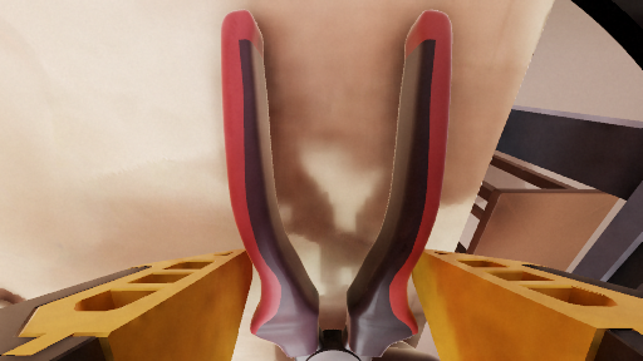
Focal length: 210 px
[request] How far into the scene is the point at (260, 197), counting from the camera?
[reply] It's about 2.7 inches away.
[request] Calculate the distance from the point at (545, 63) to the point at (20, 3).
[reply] Around 50.1 inches, point to point.
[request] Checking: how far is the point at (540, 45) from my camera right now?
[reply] About 30.6 inches from the camera.
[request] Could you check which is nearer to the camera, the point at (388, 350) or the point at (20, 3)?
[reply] The point at (20, 3) is nearer the lens.
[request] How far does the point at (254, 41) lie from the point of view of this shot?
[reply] It's about 2.6 inches away.
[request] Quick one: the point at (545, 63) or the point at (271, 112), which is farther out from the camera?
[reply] The point at (545, 63) is more distant.
